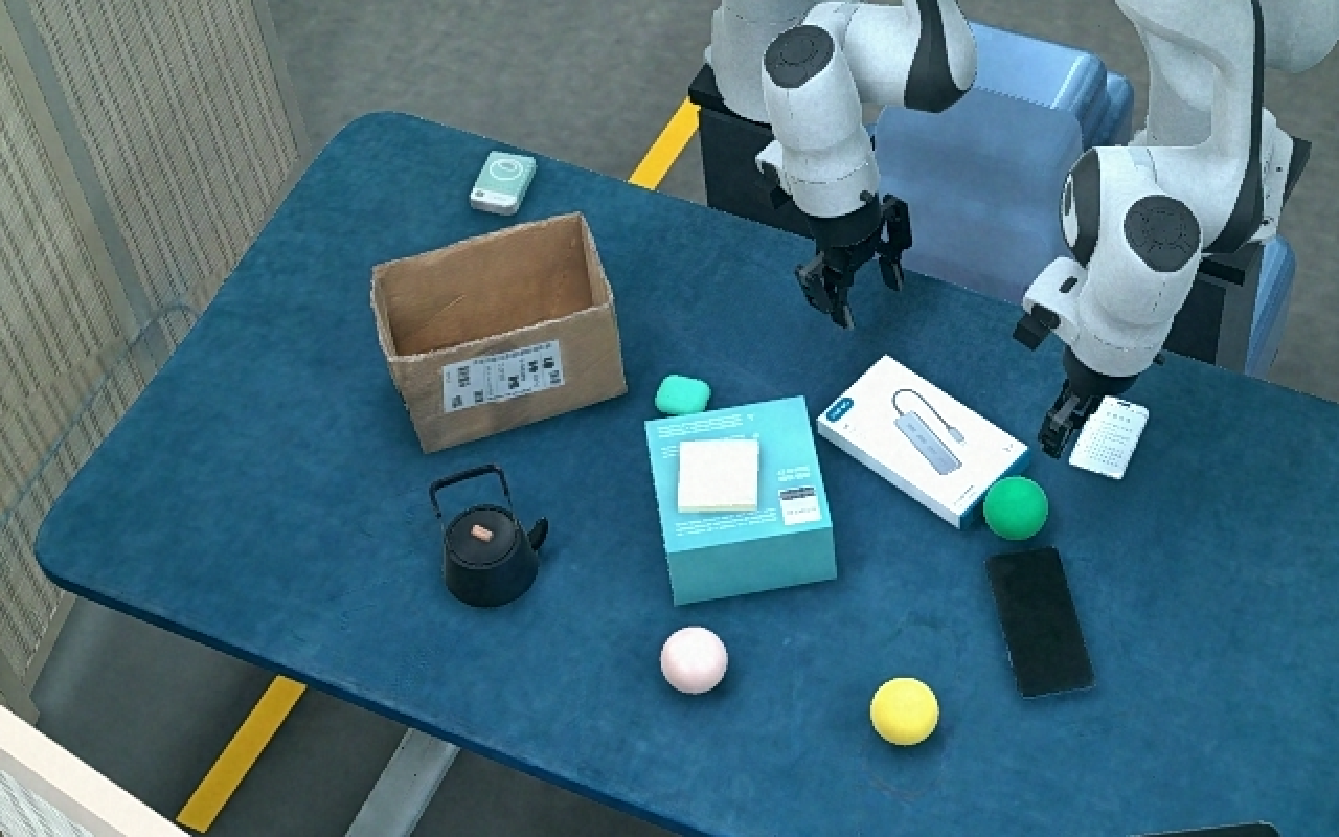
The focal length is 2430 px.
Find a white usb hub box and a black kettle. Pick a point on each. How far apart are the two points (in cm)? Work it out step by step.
White usb hub box: at (917, 413), depth ≈ 248.6 cm
Black kettle: at (515, 576), depth ≈ 240.4 cm
Difference in the image plane ≈ 43.7 cm
Depth difference = 248.6 - 240.4 = 8.2 cm
Distance = sqrt(difference in the image plane^2 + depth difference^2) = sqrt(43.7^2 + 8.2^2) = 44.5 cm
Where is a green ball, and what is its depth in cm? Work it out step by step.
Location: (1007, 496)
Edges: (983, 508), (1048, 508)
Size in the image = 1048 - 983 = 65 px
Physical size ≈ 6.3 cm
Depth = focal length * physical size / size in the image = 2430 * 6.3 / 65 = 235.5 cm
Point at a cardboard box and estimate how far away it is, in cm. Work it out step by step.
Location: (540, 337)
Edges: (387, 363), (612, 298)
Size in the image = sqrt((612 - 387)^2 + (363 - 298)^2) = 234 px
Physical size ≈ 24.5 cm
Depth = focal length * physical size / size in the image = 2430 * 24.5 / 234 = 254.4 cm
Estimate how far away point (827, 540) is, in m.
2.346
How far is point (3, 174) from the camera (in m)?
2.961
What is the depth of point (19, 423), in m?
3.101
